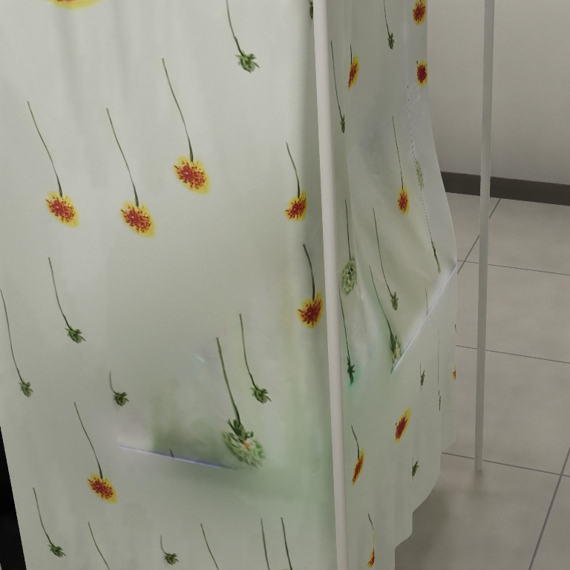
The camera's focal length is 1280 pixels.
Please compare the surface at column 26, row 77 and the surface at column 400, row 170 and say which is nearer to the camera. the surface at column 26, row 77
Is the surface at column 414, row 191 nearer to the camera than the surface at column 154, row 20, or the other way round? the surface at column 154, row 20
From the camera's point of view, is the surface at column 126, row 474 more than 5.8 meters away? Answer yes or no. no
Compute the depth of the surface at column 90, row 168 in camera coordinates. Report lengths in metres. A rough figure will do. 2.4 meters
Distance of the surface at column 416, row 45 from camera < 5 meters? Answer yes or no. yes
how far the surface at column 414, row 191 from the surface at column 26, row 77
Report lengths in metres. A rough figure will do. 1.0 meters
